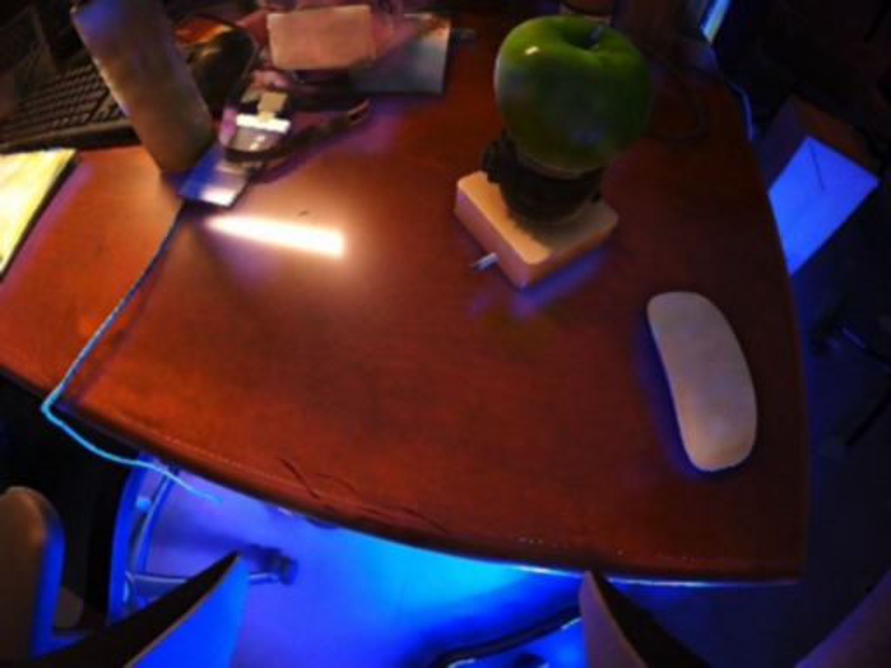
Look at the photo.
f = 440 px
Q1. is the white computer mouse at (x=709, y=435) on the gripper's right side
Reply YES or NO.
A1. YES

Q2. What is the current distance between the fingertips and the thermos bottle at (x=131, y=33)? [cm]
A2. 35.4cm

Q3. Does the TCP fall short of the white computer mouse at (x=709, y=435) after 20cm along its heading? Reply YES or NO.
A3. NO

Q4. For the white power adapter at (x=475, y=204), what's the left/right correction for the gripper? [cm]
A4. right 2.2cm

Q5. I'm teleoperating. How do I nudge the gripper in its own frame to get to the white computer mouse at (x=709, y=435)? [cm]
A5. right 15.0cm, down 2.5cm, forward 11.7cm

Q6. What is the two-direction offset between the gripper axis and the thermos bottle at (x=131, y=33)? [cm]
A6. left 21.1cm, up 23.0cm

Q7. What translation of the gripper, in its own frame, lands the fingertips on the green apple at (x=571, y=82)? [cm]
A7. right 5.7cm, up 14.1cm, forward 10.3cm

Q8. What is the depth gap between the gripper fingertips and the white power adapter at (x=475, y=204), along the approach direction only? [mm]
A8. 194mm

